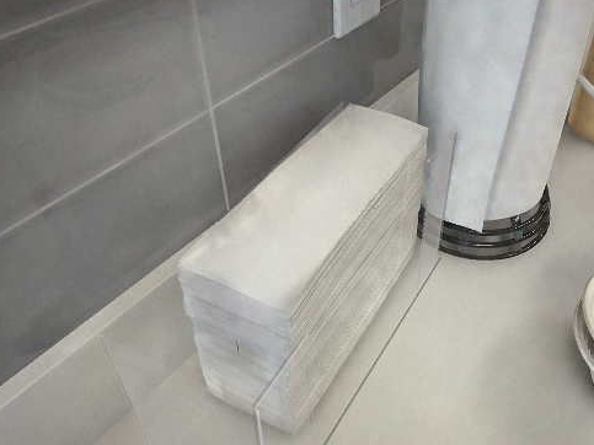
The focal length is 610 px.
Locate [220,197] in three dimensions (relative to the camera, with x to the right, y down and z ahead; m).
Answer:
(-0.062, -0.021, 0.512)

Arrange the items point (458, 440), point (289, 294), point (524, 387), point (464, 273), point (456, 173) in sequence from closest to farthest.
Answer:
point (289, 294) < point (458, 440) < point (524, 387) < point (456, 173) < point (464, 273)

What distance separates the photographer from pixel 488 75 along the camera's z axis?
1.560 feet

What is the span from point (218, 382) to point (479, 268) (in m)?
0.283

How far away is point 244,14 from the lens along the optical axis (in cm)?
44.9

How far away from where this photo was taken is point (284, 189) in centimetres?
44.9

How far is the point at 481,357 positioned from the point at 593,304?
0.107 metres

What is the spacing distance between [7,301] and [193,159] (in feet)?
0.520

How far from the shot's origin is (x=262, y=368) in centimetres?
43.4

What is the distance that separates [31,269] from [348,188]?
0.215 metres

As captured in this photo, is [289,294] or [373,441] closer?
[289,294]

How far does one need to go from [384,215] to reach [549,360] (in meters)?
0.200

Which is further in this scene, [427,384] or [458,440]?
[427,384]

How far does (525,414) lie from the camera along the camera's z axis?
478 mm

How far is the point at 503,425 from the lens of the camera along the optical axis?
47.2cm

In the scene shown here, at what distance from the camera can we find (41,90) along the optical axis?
1.155 feet

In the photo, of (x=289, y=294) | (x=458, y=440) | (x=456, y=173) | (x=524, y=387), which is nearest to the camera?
(x=289, y=294)

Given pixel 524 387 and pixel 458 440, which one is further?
pixel 524 387

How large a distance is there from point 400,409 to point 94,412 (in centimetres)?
23.8

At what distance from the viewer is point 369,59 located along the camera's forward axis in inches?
23.99

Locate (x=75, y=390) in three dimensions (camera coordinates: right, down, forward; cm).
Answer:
(-15.6, 11.9, 44.7)

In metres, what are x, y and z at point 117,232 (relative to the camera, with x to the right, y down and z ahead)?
(-0.124, 0.008, 0.438)

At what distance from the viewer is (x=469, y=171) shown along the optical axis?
54.6 centimetres
